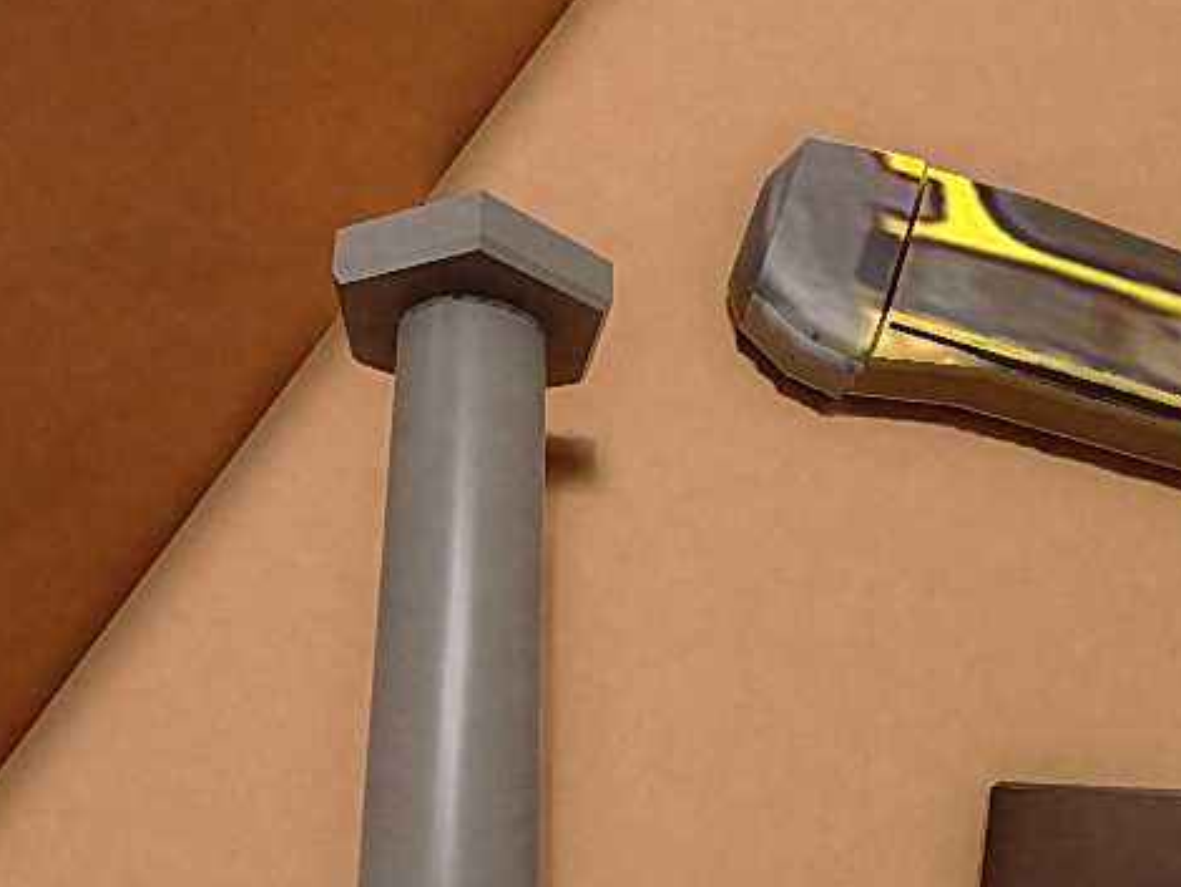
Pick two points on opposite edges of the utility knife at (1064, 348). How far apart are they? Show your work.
Physical span ≈ 3.3 cm
Opposite edges: (1045, 431), (1095, 218)
Span in pixels = √((1095 - 1045)² + (431 - 218)²) = 219 px
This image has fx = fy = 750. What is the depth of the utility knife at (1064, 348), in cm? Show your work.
Distance from the camera = focal length · physical span / span in pixels = 750 · 3.3 / 219 = 11.3 cm
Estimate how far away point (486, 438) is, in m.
0.075
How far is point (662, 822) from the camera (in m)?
0.106
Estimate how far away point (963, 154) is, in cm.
13.8
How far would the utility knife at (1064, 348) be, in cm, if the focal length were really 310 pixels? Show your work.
Distance from the camera = focal length · physical span / span in pixels = 310 · 3.3 / 219 = 4.7 cm
